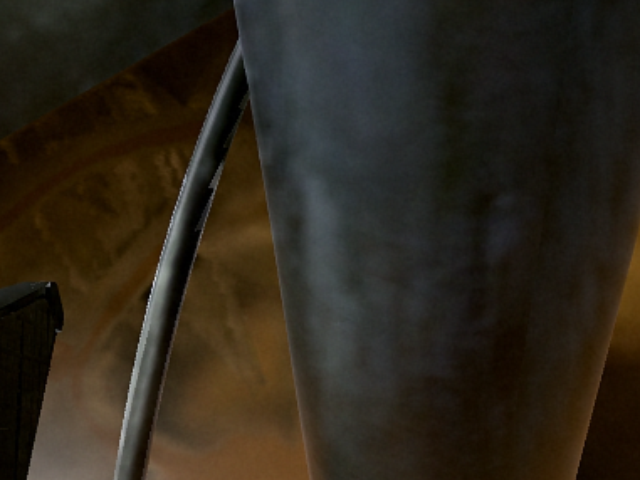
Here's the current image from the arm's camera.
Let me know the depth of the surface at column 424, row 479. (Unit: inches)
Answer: 7.7 inches
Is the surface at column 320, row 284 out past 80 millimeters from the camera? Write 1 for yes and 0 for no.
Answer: 1
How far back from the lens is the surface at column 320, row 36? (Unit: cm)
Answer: 12.2 centimeters
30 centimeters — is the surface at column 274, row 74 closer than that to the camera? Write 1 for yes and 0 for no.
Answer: 1
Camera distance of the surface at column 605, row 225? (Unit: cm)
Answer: 14.9 centimeters
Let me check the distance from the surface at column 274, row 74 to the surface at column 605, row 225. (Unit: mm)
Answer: 51 millimeters
